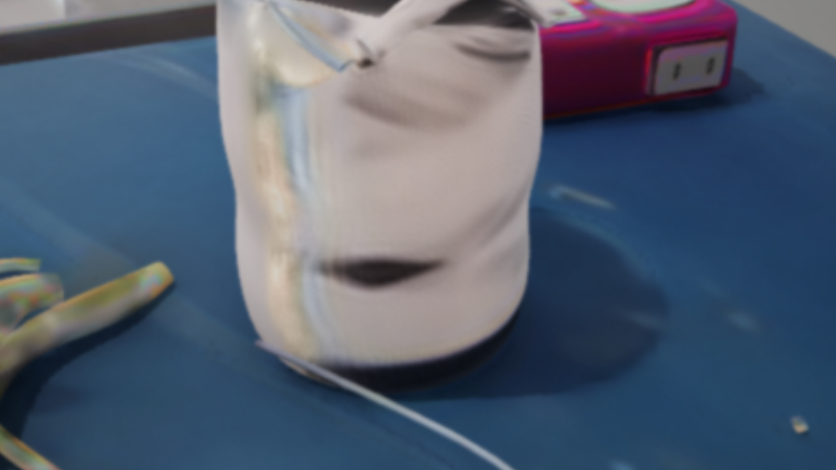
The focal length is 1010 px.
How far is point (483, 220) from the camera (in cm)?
21.5
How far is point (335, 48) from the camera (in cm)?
19.2
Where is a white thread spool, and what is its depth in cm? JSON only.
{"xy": [414, 225], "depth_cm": 20.8}
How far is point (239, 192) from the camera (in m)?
0.229
